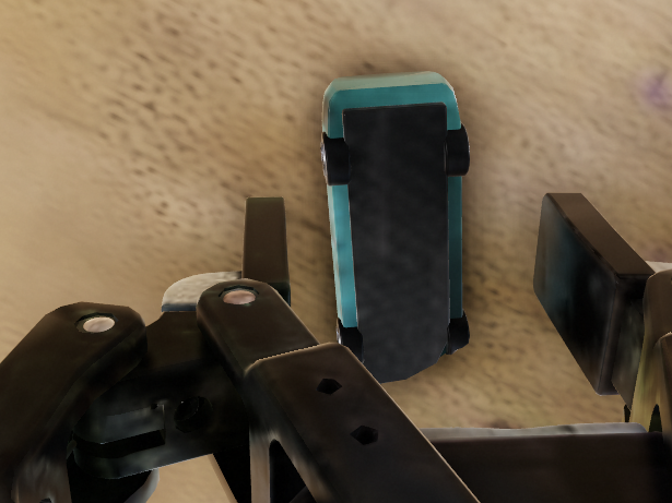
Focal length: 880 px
The toy car: lateral and vertical shift needed to align the TCP? I need it in mm.
Answer:
Left by 6 mm, then up by 1 mm
How far forward of the tool tip is the toy car, along the tool axis? I need it in mm.
Answer:
About 5 mm
Robot self-check: advance 11 mm in gripper direction; still short of point (26, 204)? (yes/no)
Answer:
Yes
gripper has to go left to reach point (26, 204)? (yes/no)
Answer:
Yes
How far past the fingertips, in the pointing direction, is point (441, 212)? I need it in mm.
Answer:
About 5 mm
